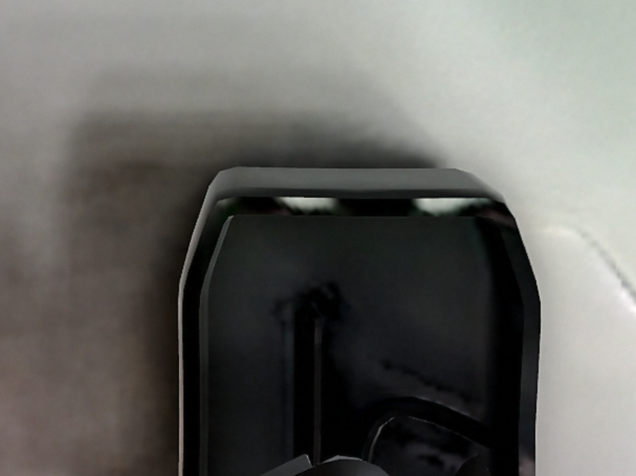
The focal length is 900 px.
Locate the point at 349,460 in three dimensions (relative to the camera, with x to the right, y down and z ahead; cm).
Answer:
(0.3, 2.1, 8.5)

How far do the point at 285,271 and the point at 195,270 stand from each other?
0.044 ft

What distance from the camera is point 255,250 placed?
13.1 cm

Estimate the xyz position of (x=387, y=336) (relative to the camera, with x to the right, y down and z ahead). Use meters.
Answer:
(0.010, 0.014, 0.134)

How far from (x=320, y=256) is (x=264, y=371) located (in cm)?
2.0

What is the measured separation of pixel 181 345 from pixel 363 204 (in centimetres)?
3.3

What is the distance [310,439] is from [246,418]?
1.0 centimetres

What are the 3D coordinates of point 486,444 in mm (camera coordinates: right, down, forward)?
(25, 31, 136)

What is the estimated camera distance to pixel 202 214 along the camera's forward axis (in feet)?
0.42

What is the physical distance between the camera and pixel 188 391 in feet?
0.43

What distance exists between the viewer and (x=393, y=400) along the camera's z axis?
5.32 inches

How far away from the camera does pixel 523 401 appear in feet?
0.43

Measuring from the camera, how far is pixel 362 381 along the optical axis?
136 millimetres

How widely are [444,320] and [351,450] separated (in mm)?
25

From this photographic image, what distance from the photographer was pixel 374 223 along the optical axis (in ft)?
0.42

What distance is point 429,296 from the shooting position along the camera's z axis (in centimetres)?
13.2

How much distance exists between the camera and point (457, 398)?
0.445ft
